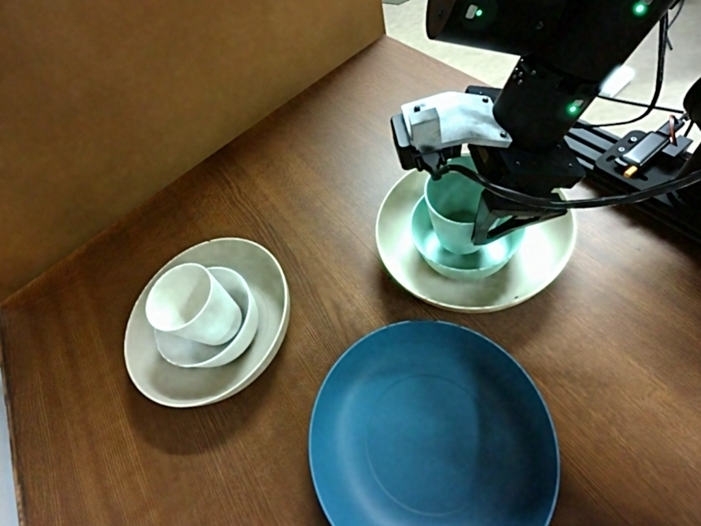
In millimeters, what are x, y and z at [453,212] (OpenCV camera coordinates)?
(118, -57, 426)

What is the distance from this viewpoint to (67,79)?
460 millimetres

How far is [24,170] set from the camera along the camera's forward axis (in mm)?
495

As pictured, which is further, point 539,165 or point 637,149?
point 637,149

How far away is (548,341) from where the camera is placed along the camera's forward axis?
1.204ft

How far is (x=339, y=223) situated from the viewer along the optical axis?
0.50 metres

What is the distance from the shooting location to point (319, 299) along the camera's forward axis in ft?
1.48

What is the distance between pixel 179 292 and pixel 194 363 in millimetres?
83

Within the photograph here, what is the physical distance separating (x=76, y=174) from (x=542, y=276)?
62.5 centimetres

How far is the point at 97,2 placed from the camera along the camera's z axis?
43.1 centimetres

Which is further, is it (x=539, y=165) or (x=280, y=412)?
(x=280, y=412)

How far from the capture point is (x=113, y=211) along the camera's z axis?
0.60m

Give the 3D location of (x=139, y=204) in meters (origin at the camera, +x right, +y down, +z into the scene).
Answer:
(-0.351, -0.098, 0.622)

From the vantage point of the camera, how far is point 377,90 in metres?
0.62

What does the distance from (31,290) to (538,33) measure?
73.4 centimetres

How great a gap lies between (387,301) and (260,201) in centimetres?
25.9

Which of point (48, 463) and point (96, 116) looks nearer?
point (48, 463)

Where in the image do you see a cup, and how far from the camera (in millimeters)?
(216, 314), 392 millimeters
